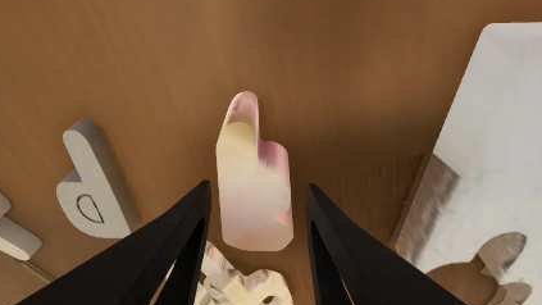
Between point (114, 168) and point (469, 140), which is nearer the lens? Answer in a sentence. Measured from the camera, the closer of point (469, 140) and point (114, 168) is point (469, 140).
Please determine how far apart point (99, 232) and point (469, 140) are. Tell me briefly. Straight-line distance, point (99, 232) to point (469, 140): 16.3 cm.
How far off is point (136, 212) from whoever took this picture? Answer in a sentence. The estimated depth of point (136, 212) from the camera is 13.9 cm.
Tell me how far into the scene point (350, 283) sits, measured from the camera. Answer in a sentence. Point (350, 283) lies at roughly 6.8 cm from the camera.
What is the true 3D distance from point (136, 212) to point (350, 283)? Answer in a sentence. The vector from point (136, 212) to point (350, 283) has a length of 11.3 cm.
